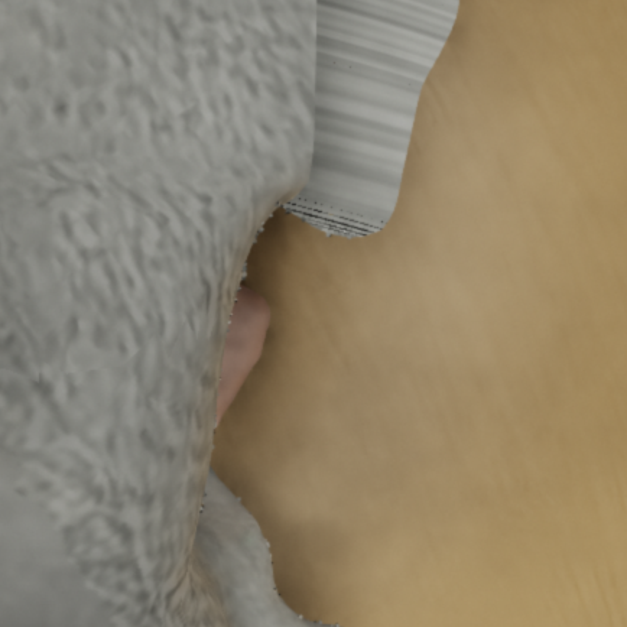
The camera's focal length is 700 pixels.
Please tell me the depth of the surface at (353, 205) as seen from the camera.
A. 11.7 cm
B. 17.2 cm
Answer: A. 11.7 cm
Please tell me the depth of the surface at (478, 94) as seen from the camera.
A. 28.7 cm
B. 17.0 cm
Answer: B. 17.0 cm
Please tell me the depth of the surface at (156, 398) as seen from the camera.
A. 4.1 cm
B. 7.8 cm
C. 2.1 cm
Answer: B. 7.8 cm
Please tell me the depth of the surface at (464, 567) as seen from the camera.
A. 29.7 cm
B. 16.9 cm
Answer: B. 16.9 cm
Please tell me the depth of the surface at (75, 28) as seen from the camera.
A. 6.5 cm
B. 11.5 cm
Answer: A. 6.5 cm
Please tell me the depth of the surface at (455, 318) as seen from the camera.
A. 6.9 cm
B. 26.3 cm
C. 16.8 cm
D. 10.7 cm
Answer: C. 16.8 cm
